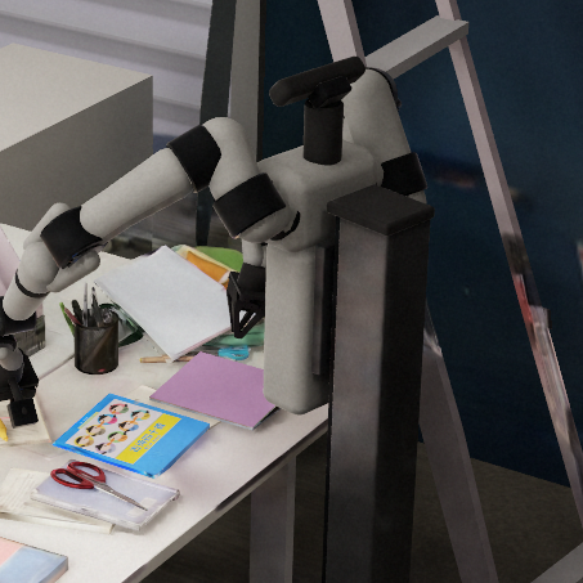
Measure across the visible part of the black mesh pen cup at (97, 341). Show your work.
True size ≈ 8.0 cm
Edges: (73, 341), (118, 342)
Apparent size = √((118 − 73)² + (342 − 341)²) = 45 px
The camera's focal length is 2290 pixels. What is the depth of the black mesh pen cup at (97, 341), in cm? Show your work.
Depth = focal length × true size / apparent size = 2290 × 8.0 / 45 = 407.1 cm
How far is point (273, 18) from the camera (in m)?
4.81
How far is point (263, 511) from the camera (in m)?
4.42
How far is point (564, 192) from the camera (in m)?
4.90
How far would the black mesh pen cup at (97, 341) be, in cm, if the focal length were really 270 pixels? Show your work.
Depth = focal length × true size / apparent size = 270 × 8.0 / 45 = 48.0 cm
